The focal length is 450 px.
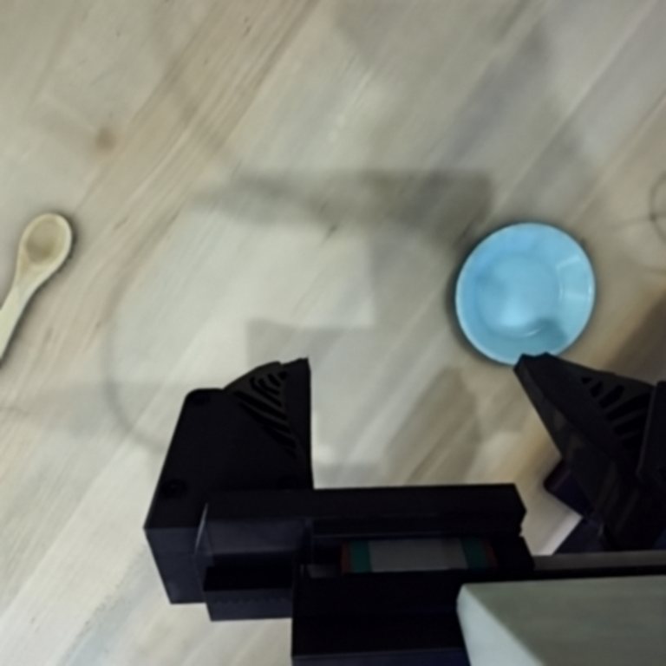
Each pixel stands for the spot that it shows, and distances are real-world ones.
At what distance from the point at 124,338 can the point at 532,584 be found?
0.240 m

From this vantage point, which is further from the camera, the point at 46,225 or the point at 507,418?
the point at 507,418

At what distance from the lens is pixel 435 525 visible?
97 millimetres

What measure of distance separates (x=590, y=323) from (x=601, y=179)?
8.3 centimetres

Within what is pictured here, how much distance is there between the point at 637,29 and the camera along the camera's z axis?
9.73 inches

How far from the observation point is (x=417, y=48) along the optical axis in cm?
24.3

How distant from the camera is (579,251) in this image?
252 millimetres

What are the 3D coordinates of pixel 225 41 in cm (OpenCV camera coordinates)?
(-5.6, -15.3, 23.8)

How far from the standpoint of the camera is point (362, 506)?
10.0 cm

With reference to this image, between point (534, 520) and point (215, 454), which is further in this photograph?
point (534, 520)

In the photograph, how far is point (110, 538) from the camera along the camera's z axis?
0.911 ft

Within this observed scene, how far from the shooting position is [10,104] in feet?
0.778

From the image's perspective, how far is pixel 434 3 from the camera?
240 millimetres

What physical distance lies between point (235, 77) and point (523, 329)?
0.213 metres

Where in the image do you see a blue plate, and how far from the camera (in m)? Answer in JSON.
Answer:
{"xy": [537, 270], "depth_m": 0.261}

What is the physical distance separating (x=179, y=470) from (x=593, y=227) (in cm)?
25.7

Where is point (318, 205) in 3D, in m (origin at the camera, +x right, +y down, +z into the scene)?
(-0.008, -0.071, 0.253)

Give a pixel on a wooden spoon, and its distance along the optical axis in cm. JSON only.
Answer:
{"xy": [50, 248], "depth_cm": 24.7}

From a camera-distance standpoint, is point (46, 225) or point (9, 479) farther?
point (9, 479)
